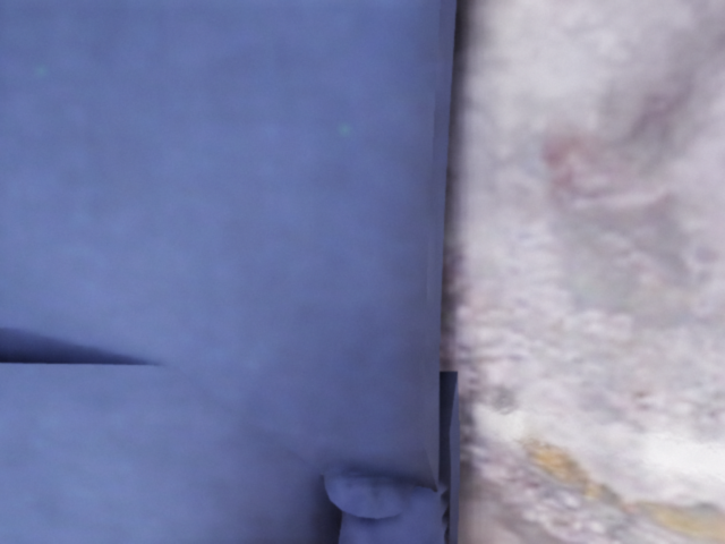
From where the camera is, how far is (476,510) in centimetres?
9.3

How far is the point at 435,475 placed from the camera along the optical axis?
79 mm

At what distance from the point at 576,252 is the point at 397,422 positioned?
0.026m

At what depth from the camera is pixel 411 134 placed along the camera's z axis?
7.0 cm

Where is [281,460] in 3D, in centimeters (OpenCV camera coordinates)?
(-0.9, 2.1, 8.3)

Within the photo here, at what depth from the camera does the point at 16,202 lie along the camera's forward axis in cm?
8.2

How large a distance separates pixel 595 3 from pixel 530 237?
0.024m

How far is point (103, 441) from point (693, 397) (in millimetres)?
65

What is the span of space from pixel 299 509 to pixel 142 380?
0.023m

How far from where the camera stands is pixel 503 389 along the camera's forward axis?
0.086m

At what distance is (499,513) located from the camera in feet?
0.303

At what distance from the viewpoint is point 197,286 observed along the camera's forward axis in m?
0.079

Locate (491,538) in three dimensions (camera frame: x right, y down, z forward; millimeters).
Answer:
(16, 34, 94)

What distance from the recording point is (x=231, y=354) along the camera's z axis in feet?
0.263

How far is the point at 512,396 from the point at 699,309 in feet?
0.073

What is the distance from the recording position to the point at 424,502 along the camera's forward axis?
0.256 feet

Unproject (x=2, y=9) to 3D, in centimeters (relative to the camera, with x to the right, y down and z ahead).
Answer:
(-3.7, -2.7, 7.6)

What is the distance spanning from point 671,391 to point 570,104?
0.109 feet
